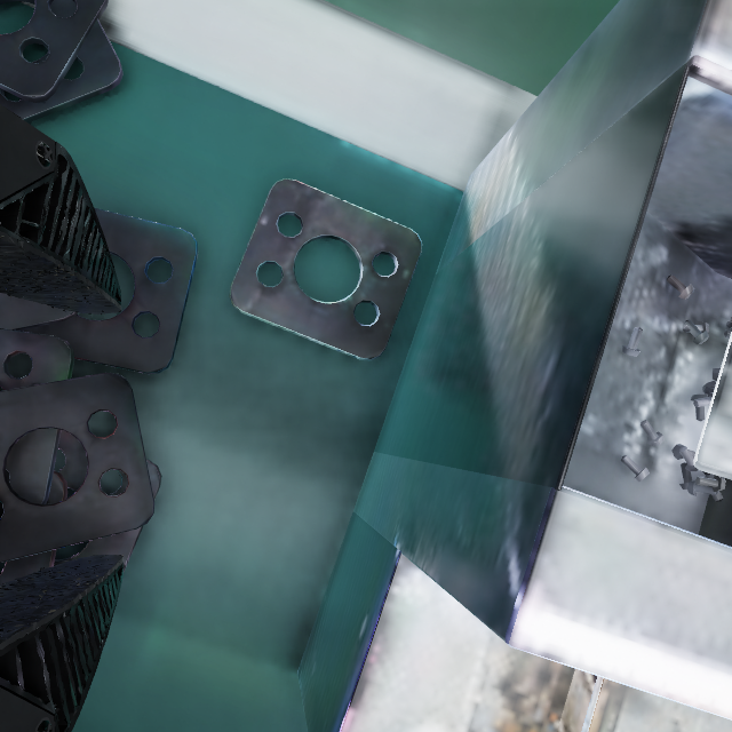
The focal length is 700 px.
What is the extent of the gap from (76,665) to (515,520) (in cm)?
10.1

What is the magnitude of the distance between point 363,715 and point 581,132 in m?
0.14

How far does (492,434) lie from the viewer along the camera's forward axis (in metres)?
0.13

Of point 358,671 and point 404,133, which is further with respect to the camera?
point 404,133

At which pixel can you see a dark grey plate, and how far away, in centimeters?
(22, 410), 21.8 centimeters

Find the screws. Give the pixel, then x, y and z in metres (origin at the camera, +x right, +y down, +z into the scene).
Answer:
(689, 455), at (0.075, 0.021, 0.163)

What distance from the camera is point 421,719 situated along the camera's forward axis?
16.2cm

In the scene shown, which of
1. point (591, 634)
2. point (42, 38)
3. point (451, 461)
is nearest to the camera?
point (591, 634)

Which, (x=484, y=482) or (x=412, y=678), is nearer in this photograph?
(x=484, y=482)

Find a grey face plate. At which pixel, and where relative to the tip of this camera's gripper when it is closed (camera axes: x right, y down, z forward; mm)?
(392, 237), offset (80, -65, 56)

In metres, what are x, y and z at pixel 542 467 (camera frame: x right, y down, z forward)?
(0.027, 0.015, 0.105)

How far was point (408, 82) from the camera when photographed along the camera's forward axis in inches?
10.33

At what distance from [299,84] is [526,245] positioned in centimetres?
13.9

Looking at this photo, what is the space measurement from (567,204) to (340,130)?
5.47 inches

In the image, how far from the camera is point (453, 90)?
10.43 inches

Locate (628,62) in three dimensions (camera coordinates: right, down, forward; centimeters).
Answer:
(5.0, -5.8, 13.4)

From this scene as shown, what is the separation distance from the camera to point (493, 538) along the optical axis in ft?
0.37

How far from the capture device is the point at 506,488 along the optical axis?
0.380ft

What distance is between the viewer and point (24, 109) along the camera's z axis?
0.23 meters

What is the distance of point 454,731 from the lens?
6.43 inches
